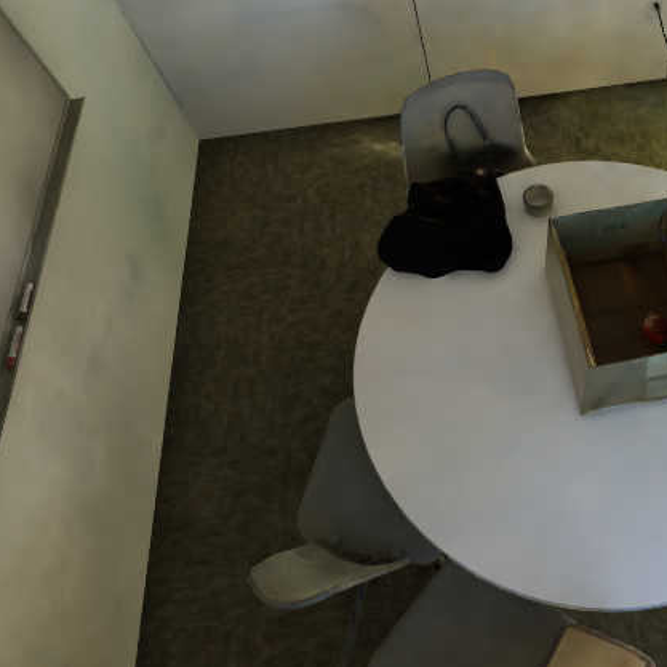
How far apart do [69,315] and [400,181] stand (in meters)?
1.529

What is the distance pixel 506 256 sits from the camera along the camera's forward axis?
2219 millimetres

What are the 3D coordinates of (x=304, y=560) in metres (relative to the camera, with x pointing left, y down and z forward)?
(0.043, 0.568, 2.090)

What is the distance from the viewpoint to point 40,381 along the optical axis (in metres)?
2.437

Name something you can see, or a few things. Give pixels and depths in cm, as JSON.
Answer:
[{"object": "cardboard box", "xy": [607, 309], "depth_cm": 205.6}, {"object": "black cloth", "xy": [443, 245], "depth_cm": 224.1}]

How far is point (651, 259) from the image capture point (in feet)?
6.857

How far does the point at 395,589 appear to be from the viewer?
8.555ft

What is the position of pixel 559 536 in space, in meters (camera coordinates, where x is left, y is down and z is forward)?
(-0.563, 0.492, 1.829)

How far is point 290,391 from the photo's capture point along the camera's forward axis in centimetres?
307.5

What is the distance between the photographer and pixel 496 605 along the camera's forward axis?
2.052 m

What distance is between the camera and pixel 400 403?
2118 millimetres

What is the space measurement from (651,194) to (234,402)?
1780mm

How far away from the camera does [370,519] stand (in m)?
2.267
